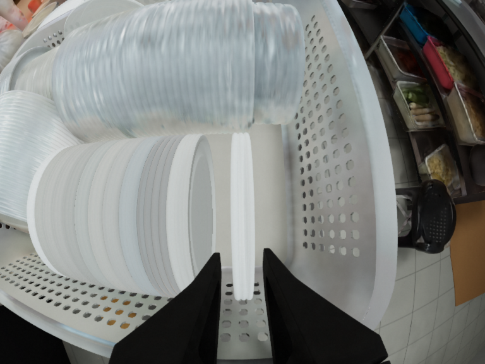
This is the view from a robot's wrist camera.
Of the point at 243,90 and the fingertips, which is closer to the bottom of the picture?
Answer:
The fingertips are closer to the bottom edge than the point at 243,90.
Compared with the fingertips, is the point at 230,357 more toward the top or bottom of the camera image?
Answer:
The point at 230,357 is closer to the bottom edge than the fingertips.
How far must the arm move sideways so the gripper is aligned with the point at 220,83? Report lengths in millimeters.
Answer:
Approximately 13 millimeters left.
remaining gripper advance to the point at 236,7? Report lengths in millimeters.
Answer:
68 millimeters in the pointing direction.
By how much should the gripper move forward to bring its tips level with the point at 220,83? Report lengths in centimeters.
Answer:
Roughly 6 centimeters.
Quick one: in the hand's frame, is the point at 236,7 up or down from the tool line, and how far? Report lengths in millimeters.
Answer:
The gripper's vertical error to the point at 236,7, expressed in its own frame, is 144 millimeters up.
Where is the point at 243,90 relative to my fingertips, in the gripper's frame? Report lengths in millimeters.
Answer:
Move the gripper 2 millimeters right, 83 millimeters up and 63 millimeters forward.
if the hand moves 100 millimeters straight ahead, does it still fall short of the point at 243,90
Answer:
No.
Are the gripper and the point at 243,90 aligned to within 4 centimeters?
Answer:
No.
